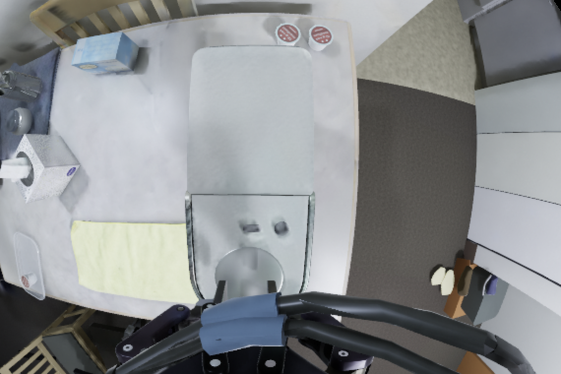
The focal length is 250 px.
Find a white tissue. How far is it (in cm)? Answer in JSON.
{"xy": [19, 169], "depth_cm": 36.3}
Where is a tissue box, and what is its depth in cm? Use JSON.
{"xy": [42, 183], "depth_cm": 41.5}
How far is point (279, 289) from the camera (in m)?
0.219
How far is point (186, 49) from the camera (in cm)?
46.5
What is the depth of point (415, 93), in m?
1.154
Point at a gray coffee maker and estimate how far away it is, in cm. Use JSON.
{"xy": [241, 97], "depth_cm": 19.9}
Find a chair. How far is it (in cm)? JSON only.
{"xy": [60, 343], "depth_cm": 97.7}
